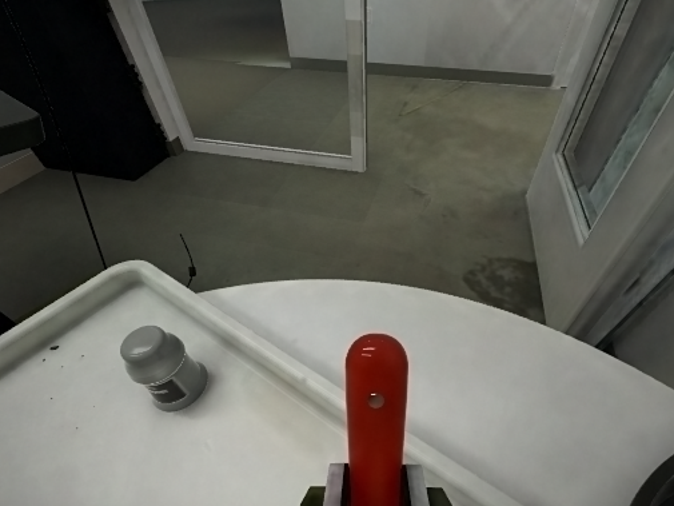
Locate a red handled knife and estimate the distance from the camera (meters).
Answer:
(385, 366), 0.089 meters

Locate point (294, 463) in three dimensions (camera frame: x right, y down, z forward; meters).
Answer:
(-0.029, 0.152, 0.245)

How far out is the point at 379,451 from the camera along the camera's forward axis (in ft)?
0.313

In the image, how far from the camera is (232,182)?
75.31 inches

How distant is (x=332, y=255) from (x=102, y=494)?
1.214 meters

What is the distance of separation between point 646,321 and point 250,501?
1.036 meters

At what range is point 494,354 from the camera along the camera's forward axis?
29.5cm

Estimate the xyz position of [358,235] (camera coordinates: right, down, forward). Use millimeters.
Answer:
(107, -79, 1522)

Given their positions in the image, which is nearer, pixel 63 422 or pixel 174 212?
pixel 63 422

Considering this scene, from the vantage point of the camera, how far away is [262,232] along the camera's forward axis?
158.2 centimetres

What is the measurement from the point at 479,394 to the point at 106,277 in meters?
0.373

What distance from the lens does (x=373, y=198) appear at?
1.722 metres

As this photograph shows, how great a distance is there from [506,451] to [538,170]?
158.9 cm

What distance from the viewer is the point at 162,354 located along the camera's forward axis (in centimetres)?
24.9

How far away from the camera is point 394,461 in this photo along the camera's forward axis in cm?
9.7

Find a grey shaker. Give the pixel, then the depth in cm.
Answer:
(146, 354), 24.1 cm

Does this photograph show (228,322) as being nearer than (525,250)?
Yes

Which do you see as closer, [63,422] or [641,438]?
[641,438]

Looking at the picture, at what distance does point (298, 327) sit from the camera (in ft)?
1.098
